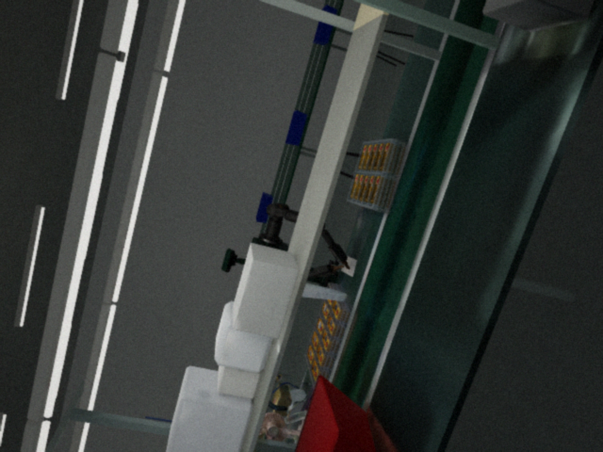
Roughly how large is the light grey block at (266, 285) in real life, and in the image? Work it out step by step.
True size: about 38.5 cm
Edge pixels: (253, 333), (276, 249)
Size in the image = sqrt((276 - 253)^2 + (333 - 249)^2) = 87 px
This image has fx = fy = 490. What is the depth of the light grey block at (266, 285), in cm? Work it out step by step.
Distance = focal length * true size / size in the image = 490 * 38.5 / 87 = 216.8 cm
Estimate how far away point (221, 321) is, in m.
2.324
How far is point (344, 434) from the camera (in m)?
1.817
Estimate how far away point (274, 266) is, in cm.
202.5
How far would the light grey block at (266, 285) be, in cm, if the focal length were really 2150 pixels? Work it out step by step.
Distance = focal length * true size / size in the image = 2150 * 38.5 / 87 = 951.4 cm
